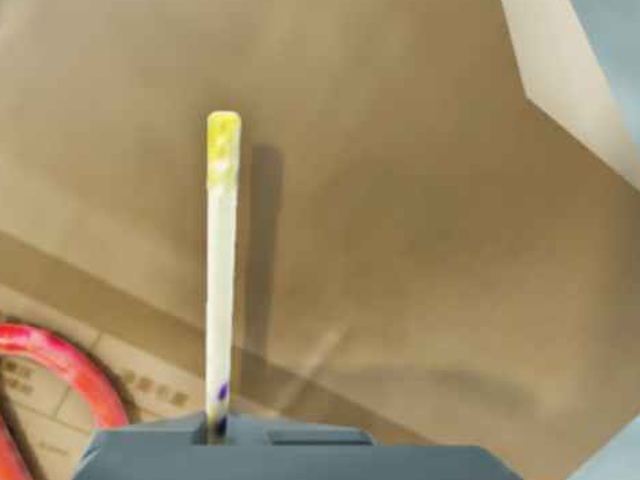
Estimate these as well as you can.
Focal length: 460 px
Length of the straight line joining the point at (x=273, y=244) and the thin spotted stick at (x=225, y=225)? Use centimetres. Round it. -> 4 cm
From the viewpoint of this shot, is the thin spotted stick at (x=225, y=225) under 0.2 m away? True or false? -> true
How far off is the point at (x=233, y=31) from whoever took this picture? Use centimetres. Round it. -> 12 cm
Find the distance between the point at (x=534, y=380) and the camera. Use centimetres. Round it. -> 20 cm
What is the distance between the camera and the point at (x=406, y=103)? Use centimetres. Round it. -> 14 cm
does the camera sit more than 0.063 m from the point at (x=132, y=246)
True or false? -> true
